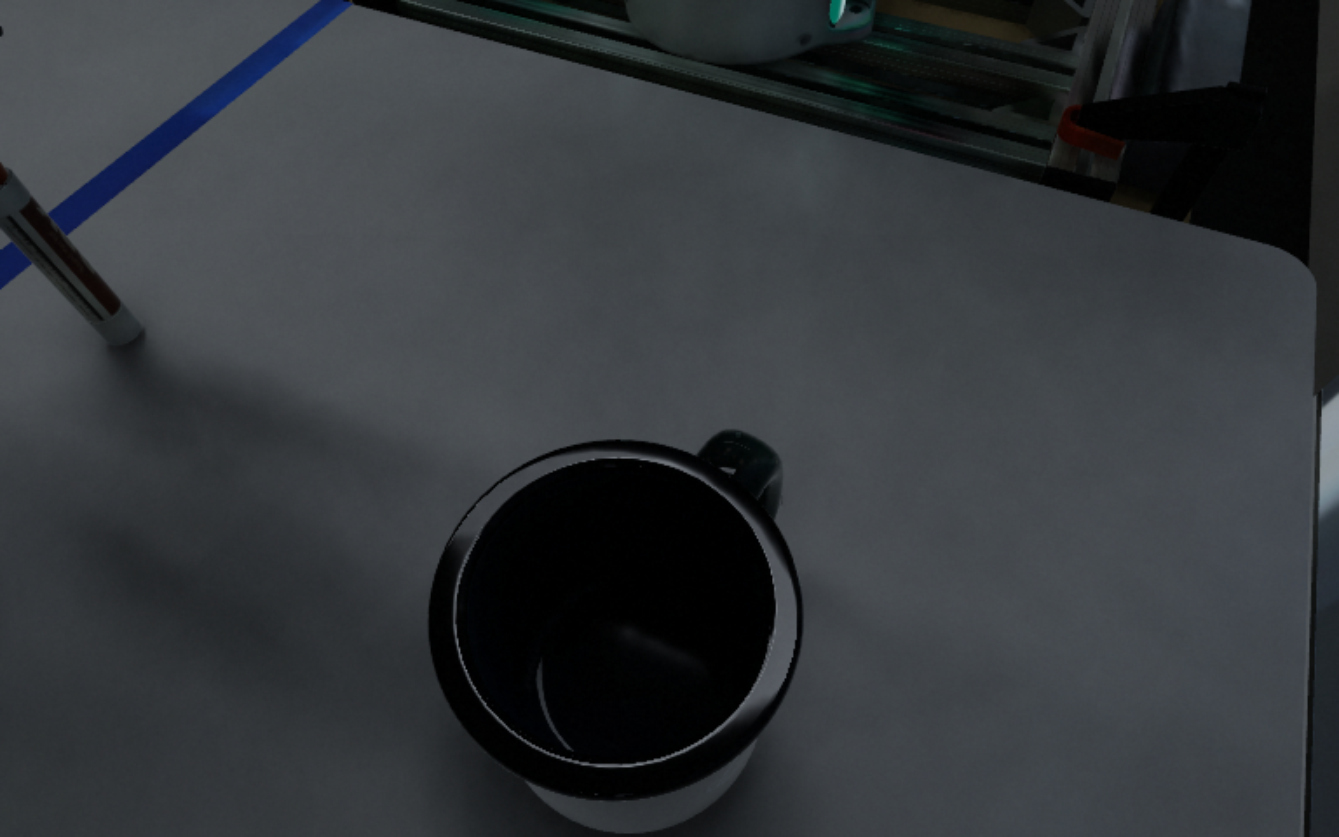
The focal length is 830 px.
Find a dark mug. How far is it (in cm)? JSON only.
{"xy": [659, 625], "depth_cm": 30.5}
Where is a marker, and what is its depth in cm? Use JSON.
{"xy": [18, 222], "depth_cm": 33.5}
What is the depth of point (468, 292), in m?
0.418
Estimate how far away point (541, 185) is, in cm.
46.3
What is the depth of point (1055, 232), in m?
0.438
